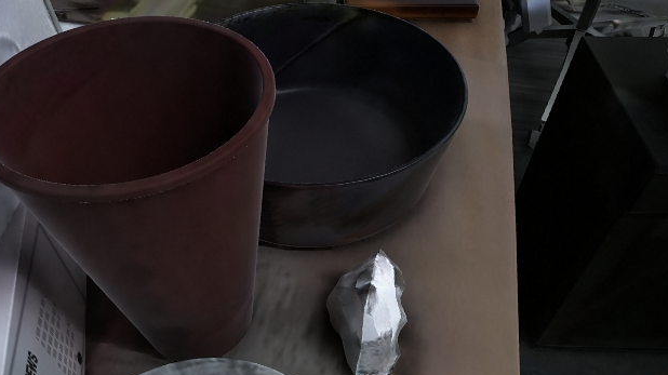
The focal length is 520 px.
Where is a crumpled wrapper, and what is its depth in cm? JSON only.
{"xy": [372, 351], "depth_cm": 22.4}
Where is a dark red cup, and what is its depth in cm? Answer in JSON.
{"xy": [125, 190], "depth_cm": 12.8}
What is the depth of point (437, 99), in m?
0.31
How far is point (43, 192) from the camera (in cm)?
12.8
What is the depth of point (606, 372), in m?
1.06
